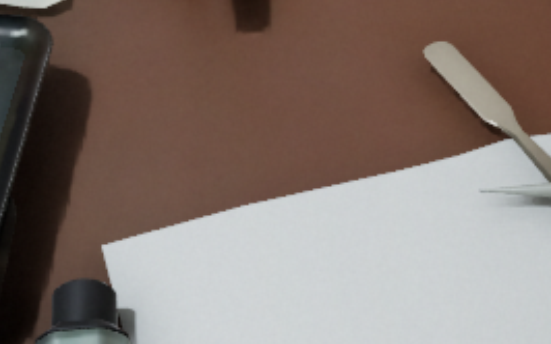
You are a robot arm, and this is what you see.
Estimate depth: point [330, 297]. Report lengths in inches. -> 6.7
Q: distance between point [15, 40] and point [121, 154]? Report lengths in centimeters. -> 3.3
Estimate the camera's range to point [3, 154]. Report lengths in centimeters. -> 17.3
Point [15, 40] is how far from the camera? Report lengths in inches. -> 7.6
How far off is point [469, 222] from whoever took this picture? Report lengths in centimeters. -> 18.2
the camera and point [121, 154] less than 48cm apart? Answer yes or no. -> Yes
